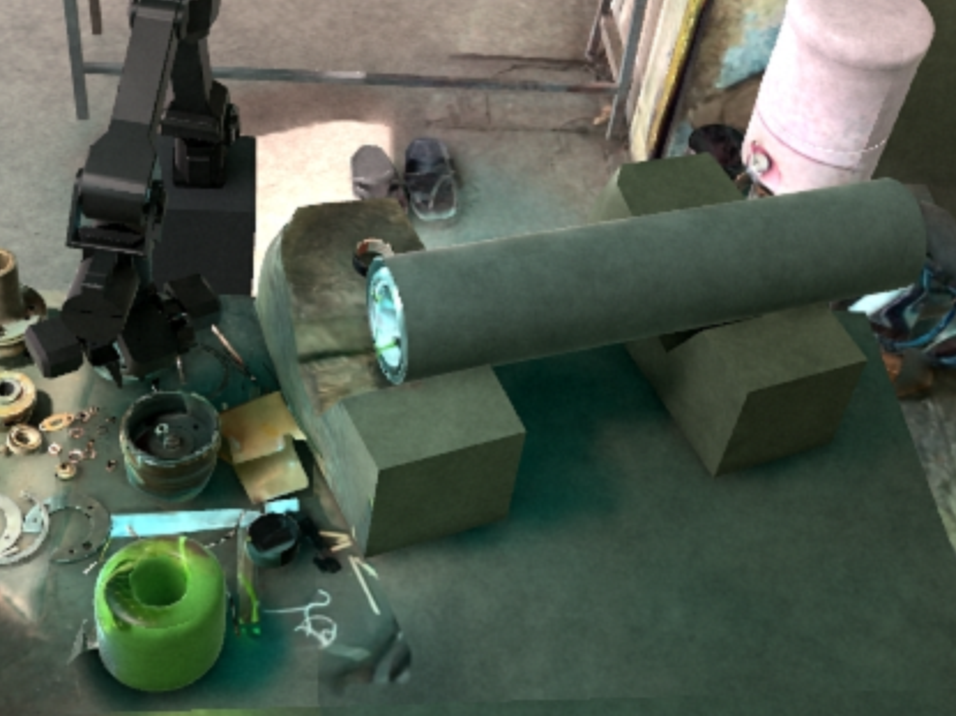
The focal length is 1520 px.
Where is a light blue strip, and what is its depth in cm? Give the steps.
Pixel: (229, 519)
Edges: (113, 525), (239, 518)
Size in the image = √((239 − 113)² + (525 − 518)²) = 126 px
Real size ≈ 12.2 cm
Distance from the camera = focal length × real size ÷ size in the image = 1520 × 12.2 ÷ 126 = 147.2 cm
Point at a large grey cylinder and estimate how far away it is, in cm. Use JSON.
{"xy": [448, 334], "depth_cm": 149.8}
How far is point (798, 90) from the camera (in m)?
2.809
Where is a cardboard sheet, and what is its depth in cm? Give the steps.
Pixel: (252, 427)
Edges: (246, 401), (278, 496)
Size in the image = √((278 − 246)² + (496 − 401)²) = 100 px
Real size ≈ 10.9 cm
Distance from the camera = focal length × real size ÷ size in the image = 1520 × 10.9 ÷ 100 = 165.7 cm
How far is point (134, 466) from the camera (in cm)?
149.4
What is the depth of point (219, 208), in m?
1.840
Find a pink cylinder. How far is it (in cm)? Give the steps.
Pixel: (802, 123)
Edges: (767, 65), (900, 107)
Size in the image = √((900 − 767)² + (107 − 65)²) = 139 px
Real size ≈ 26.2 cm
Distance from the camera = focal length × real size ÷ size in the image = 1520 × 26.2 ÷ 139 = 286.5 cm
